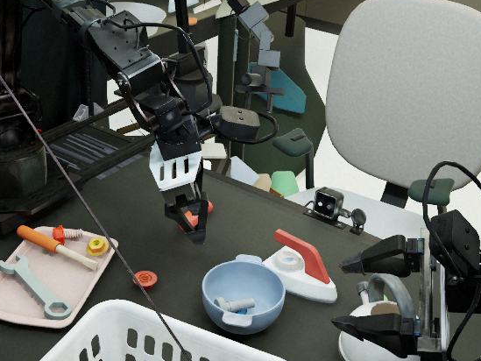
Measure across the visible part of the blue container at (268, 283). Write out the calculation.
Physical size ≈ 12.1 cm
Edges: (214, 267), (271, 324)
Size in the image = √((271 − 214)² + (324 − 267)²) = 81 px
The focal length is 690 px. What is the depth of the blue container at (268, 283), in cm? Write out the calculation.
Depth = focal length × physical size / size in the image = 690 × 12.1 / 81 = 103.1 cm
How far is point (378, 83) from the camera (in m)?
1.782
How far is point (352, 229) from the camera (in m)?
1.215
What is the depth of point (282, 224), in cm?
122.1
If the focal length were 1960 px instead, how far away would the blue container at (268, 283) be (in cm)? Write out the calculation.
Depth = focal length × physical size / size in the image = 1960 × 12.1 / 81 = 292.8 cm
